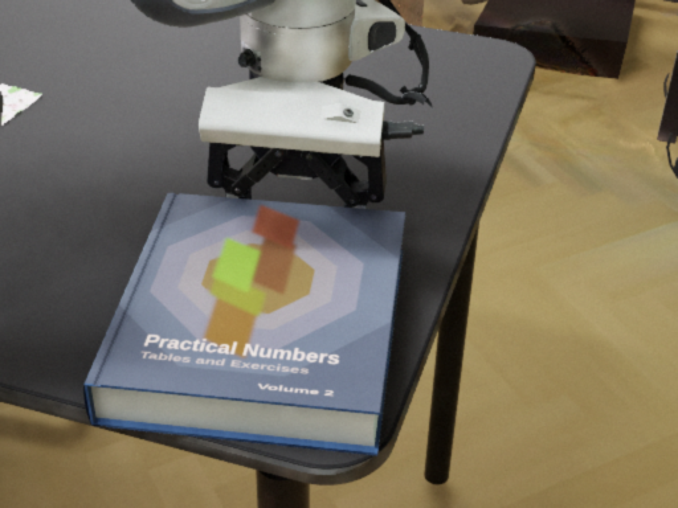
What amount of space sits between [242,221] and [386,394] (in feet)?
0.656

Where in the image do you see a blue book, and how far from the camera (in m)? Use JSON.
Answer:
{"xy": [264, 355], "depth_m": 0.780}

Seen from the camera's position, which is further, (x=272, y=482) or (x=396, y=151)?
(x=396, y=151)

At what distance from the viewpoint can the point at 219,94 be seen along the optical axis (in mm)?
799

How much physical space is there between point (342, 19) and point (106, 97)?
1.398ft

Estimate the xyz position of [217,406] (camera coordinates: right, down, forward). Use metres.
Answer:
(-0.085, 0.107, 0.762)

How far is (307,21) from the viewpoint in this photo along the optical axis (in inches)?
31.14

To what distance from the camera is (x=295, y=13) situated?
0.788m

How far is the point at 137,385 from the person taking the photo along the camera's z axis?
0.754m

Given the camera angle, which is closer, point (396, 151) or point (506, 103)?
point (396, 151)

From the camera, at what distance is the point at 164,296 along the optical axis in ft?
2.721

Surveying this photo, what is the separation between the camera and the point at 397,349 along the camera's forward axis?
85.1 cm

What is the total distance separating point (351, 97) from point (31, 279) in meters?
0.319

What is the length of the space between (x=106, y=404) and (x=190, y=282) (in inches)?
4.74

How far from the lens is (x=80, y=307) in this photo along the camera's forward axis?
0.883 m

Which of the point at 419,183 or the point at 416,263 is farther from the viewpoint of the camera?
the point at 419,183

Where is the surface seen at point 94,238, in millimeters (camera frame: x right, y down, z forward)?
(-214, -13, 957)

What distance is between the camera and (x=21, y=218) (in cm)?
97.8
